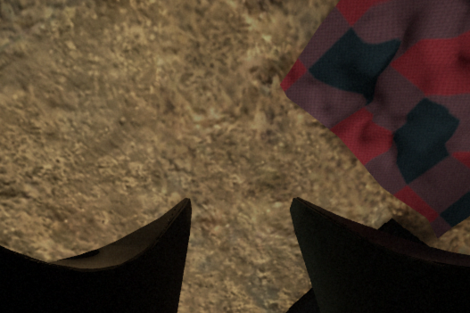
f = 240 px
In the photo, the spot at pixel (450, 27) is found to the right of the gripper.
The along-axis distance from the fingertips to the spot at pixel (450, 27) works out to 6.2 in.
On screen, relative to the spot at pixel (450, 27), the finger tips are lower.
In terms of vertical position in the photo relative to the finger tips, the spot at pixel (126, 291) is further down.
